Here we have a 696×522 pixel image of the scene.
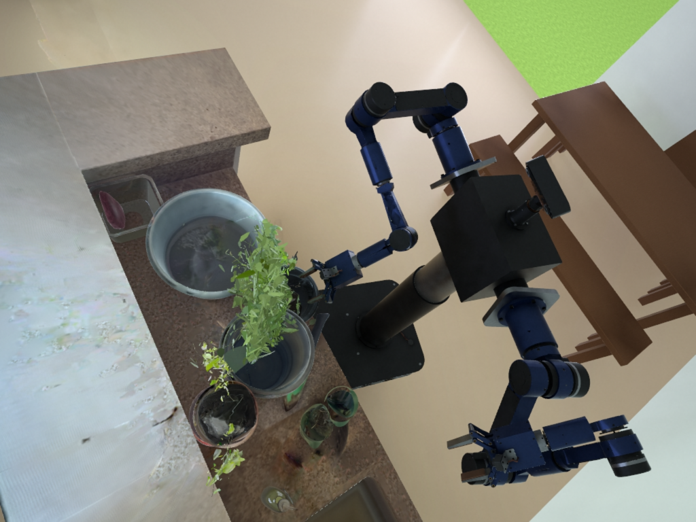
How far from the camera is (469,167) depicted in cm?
124.1

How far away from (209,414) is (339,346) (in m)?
1.048

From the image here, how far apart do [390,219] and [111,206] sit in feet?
2.829

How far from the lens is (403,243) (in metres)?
1.150

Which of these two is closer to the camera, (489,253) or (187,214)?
(489,253)

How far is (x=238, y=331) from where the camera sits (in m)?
1.252

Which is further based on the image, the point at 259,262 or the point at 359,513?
the point at 359,513

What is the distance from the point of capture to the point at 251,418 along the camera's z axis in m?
1.037

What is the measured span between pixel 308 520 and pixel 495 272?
951 mm

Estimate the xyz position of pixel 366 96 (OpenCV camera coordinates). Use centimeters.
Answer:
(4.7, -41.6, 108.1)

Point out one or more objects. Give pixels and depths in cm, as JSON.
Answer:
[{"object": "leafy green plant", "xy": [265, 312], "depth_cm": 90.4}, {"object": "green cut bottle planter", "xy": [315, 432], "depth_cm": 126.1}, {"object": "clear soap pump bottle", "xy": [273, 496], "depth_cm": 113.7}]

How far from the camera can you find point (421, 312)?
1.628 m

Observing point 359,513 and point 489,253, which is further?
point 359,513

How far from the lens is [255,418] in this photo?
41.14 inches

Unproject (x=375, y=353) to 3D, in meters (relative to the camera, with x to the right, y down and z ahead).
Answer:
(0.131, 0.442, 2.043)

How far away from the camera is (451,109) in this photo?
4.074 ft

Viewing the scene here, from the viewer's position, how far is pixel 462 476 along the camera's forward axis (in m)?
0.949

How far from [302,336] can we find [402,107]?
696mm
